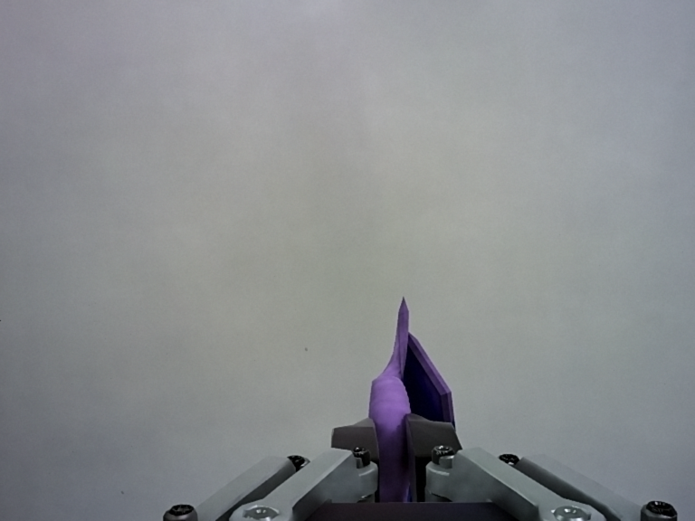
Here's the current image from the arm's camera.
The distance between the lens and the point at column 353, row 282 is 63 cm.
From where the picture was taken, the point at column 297, row 369 is about 66 cm away.
Comparing how far the point at column 342, row 42 and the point at column 378, row 338 are from the camera, the nearer is the point at column 342, row 42.
A straight line from the point at column 214, row 63 to the point at column 297, row 369 would be 29 cm long.
distance from the point at column 378, row 338 to the point at column 682, row 155 is roughly 30 cm
